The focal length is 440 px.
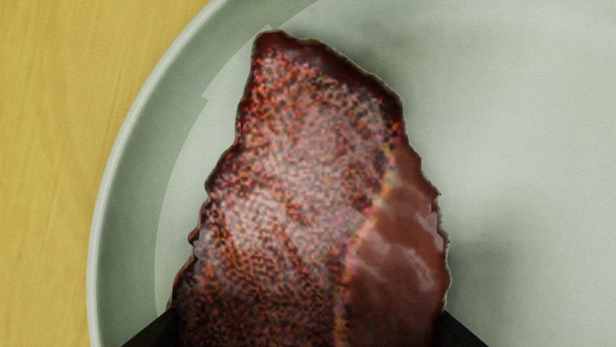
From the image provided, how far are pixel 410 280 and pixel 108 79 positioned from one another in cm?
11.5

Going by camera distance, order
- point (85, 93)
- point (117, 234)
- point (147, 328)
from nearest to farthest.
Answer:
point (147, 328), point (117, 234), point (85, 93)

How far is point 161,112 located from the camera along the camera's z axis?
0.394 feet

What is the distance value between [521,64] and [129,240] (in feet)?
0.407

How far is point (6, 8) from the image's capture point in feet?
0.484

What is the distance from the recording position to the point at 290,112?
100 millimetres

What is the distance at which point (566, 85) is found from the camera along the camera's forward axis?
0.128 m

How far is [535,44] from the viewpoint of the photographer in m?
0.127

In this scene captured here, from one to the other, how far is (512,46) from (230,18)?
80 millimetres

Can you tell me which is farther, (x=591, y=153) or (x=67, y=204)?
(x=67, y=204)

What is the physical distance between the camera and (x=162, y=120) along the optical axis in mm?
122

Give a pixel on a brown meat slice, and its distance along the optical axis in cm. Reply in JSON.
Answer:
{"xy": [303, 239], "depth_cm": 10.2}

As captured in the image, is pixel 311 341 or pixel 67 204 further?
pixel 67 204

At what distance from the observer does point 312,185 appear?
0.331 feet

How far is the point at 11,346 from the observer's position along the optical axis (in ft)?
0.522

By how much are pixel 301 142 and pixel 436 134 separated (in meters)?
0.052

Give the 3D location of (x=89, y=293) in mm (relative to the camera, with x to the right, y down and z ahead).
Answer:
(-58, 32, 118)

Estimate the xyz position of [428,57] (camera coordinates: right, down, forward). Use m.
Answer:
(0.036, -0.034, 0.130)
